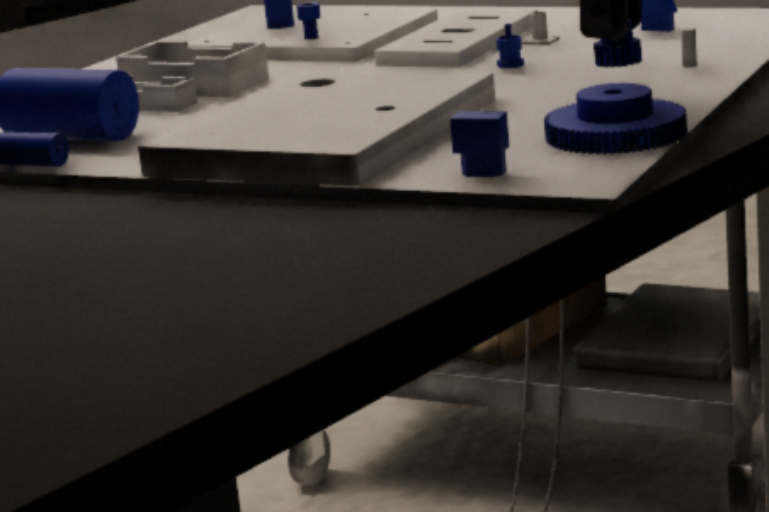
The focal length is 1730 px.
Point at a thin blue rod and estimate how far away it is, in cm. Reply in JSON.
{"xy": [53, 155], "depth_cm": 76.7}
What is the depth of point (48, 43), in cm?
109.2
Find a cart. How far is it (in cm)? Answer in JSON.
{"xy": [541, 381], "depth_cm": 242.5}
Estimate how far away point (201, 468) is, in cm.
51.6
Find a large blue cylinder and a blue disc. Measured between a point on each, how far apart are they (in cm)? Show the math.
Large blue cylinder: at (67, 91), depth ~ 79.7 cm
Blue disc: at (570, 126), depth ~ 74.7 cm
Offset in the image plane ~ 23.4 cm
Depth offset = 79.7 - 74.7 = 5.0 cm
Straight-line distance = sqrt(offset in the image plane**2 + depth offset**2) = sqrt(23.4**2 + 5.0**2) = 23.9 cm
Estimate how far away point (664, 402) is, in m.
2.33
